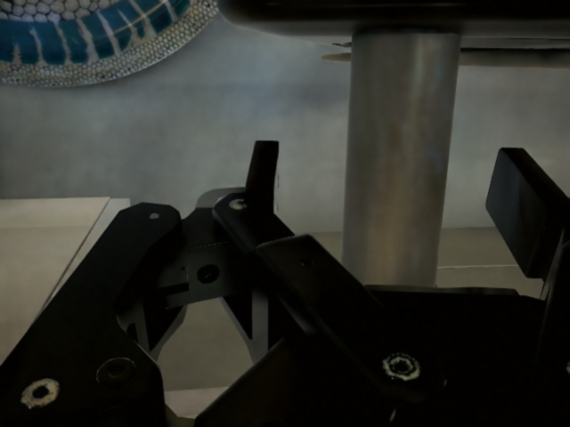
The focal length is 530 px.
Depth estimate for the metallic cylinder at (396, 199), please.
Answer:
153 millimeters
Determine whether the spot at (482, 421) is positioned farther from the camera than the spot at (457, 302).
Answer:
no
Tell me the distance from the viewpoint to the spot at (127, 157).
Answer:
560 millimeters
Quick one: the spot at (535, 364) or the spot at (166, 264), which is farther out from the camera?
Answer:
the spot at (166, 264)
